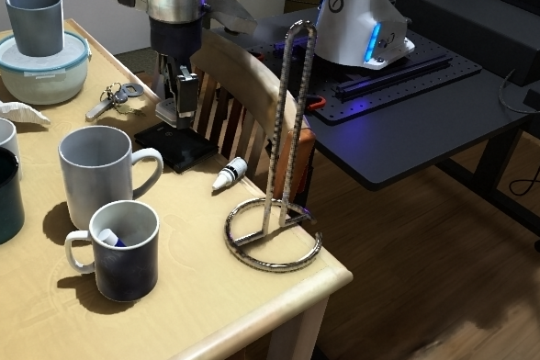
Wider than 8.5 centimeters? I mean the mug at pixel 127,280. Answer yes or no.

yes

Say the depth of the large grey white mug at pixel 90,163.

around 73.9 centimeters

